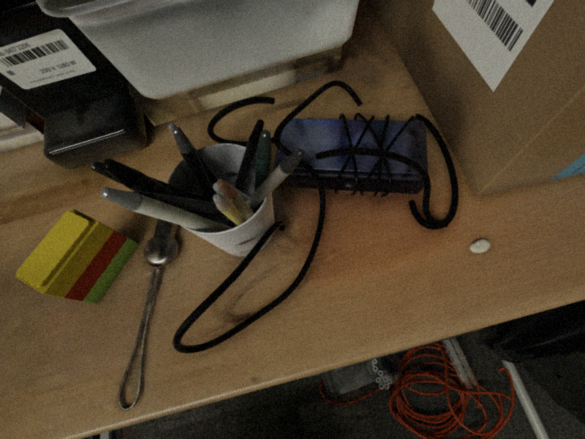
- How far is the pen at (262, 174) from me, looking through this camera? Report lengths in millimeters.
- 175 millimetres
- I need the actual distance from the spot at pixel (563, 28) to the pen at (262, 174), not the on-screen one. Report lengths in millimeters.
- 188 millimetres
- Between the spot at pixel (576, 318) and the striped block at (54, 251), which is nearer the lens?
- The striped block at (54, 251)
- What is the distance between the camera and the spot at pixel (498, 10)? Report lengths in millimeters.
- 197 millimetres
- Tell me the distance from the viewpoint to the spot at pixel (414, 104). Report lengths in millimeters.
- 326 millimetres
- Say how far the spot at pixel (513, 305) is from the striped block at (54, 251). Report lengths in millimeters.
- 368 millimetres
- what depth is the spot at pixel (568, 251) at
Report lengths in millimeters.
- 246 millimetres
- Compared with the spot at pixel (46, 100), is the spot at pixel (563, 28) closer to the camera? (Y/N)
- Y
